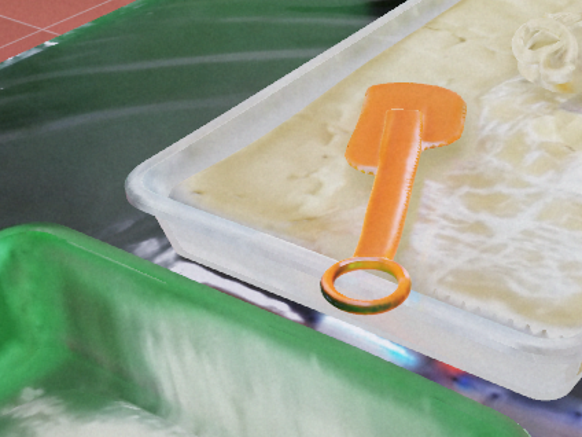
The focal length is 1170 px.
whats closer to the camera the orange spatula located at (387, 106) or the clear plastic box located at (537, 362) Looks like the clear plastic box.
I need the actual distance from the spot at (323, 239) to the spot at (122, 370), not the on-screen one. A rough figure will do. ~8 centimetres
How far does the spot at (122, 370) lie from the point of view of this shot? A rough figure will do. I'd say 39 centimetres.
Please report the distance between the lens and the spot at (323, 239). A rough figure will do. Maybe 42 centimetres.
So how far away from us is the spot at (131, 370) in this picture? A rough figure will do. 39 centimetres, roughly.
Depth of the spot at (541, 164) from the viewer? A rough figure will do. That's 46 centimetres.
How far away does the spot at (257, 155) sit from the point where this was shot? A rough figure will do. 48 centimetres, roughly.
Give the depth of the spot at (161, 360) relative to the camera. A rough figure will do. Around 38 centimetres.
